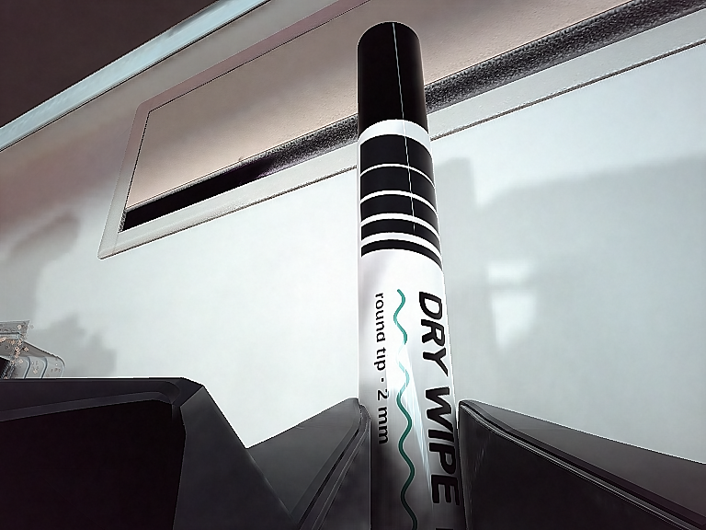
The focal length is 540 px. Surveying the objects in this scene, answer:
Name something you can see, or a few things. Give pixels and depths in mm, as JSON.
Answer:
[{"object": "whiteboard marker", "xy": [431, 480], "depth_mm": 74}]

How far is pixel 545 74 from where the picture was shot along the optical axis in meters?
0.201

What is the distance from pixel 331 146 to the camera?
0.248m

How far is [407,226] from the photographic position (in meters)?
0.095

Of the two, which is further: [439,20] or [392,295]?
[439,20]

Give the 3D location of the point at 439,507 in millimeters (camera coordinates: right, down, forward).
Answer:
(12, 32, 73)

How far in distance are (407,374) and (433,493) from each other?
0.017m

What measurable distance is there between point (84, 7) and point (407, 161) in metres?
0.313

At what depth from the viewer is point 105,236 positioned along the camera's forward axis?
309 millimetres

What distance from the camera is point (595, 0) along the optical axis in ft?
0.672

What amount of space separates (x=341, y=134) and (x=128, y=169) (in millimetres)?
154

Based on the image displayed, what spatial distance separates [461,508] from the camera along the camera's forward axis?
76 mm

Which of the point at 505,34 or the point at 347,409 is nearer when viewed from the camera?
the point at 347,409

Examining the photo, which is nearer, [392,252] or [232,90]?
[392,252]

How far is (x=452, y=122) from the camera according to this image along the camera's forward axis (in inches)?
8.43

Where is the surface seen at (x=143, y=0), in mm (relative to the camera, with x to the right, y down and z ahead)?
(-124, -157, 323)

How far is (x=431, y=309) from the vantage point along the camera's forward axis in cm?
8.8
